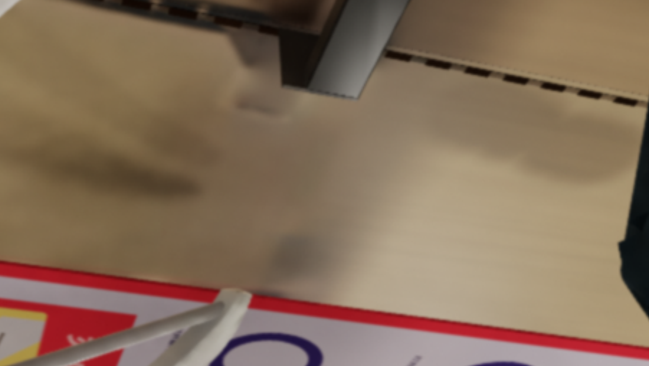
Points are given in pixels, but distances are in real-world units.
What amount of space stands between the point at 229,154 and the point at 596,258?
30.6cm

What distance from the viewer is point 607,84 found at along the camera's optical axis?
560 millimetres

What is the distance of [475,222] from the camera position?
0.664 m

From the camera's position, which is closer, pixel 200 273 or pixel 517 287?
pixel 200 273

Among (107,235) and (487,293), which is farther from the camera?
(487,293)

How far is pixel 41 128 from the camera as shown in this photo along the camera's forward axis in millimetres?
552

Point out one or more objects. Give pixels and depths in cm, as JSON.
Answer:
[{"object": "hanger", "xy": [171, 362], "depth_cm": 55.7}, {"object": "clothes rack", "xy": [370, 5], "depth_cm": 43.3}]

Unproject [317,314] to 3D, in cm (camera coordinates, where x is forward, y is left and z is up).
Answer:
(74.4, 0.6, -10.6)

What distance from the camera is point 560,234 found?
683 mm

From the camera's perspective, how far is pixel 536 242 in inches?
27.16

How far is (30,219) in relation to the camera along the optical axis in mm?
622

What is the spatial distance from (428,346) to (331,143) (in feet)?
0.935

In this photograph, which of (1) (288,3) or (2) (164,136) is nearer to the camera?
(1) (288,3)

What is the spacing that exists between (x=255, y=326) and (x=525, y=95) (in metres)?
0.311

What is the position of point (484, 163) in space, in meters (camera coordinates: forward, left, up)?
(0.611, -0.105, 0.013)

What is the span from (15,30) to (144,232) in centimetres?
19.9

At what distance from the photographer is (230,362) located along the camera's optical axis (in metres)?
0.798

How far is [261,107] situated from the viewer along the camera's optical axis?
0.552 meters
